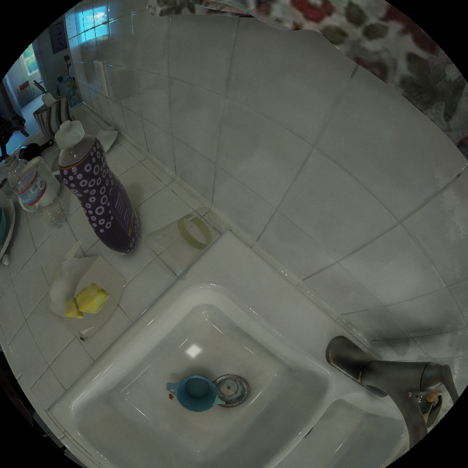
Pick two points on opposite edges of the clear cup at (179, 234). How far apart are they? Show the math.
Actual size ~ 12.1 cm
Edge pixels: (158, 265), (200, 207)
Size in pixels = sqrt((200 - 158)**2 + (265 - 207)**2) = 72 px
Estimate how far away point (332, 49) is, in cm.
7.9
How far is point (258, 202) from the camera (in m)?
0.269
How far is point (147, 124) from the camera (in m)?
0.324
